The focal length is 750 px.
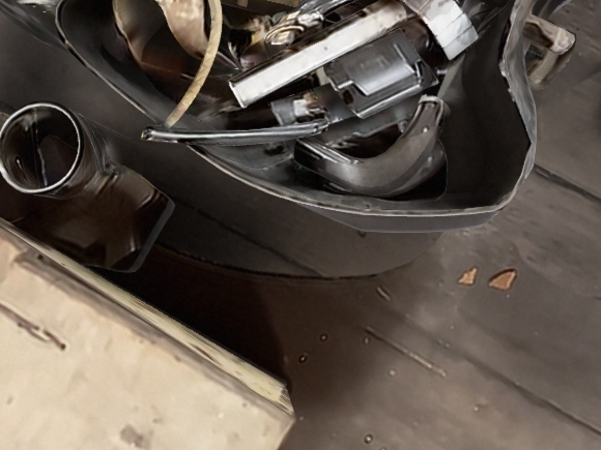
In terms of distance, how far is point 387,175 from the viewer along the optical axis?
56.8 cm

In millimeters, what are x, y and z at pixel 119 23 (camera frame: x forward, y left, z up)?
(603, 148, 165)

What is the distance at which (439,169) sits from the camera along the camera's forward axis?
584mm

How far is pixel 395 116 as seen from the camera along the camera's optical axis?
0.59 m

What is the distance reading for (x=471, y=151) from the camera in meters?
0.64

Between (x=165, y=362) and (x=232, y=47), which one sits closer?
(x=165, y=362)

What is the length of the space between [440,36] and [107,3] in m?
0.26

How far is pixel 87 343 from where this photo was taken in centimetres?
53.7

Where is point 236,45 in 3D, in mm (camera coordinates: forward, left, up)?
(625, 53, 151)

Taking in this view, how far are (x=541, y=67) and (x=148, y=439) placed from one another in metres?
0.41

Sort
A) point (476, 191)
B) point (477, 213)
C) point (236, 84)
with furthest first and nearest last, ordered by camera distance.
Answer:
point (476, 191) > point (236, 84) > point (477, 213)

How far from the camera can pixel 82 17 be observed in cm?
56.3

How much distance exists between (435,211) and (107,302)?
0.798ft

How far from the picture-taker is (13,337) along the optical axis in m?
0.54

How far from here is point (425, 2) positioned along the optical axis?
0.57m

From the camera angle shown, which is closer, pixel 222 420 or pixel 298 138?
pixel 222 420

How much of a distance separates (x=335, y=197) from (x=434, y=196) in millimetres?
77
